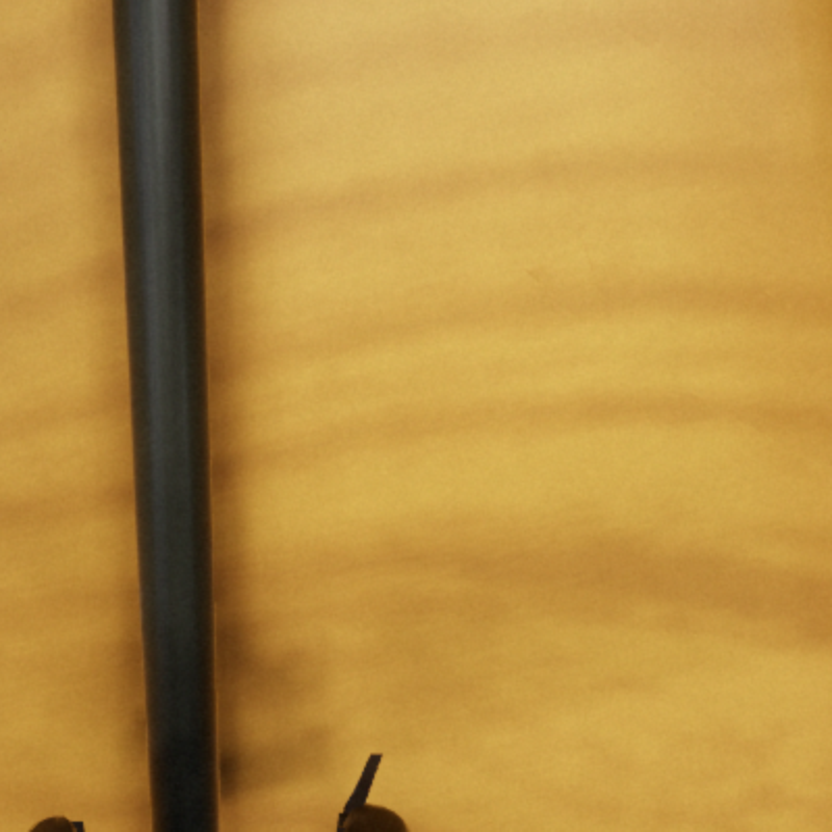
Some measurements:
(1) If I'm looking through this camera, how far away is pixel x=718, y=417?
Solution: 9.0 cm
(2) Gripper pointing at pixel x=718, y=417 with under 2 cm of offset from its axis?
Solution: no
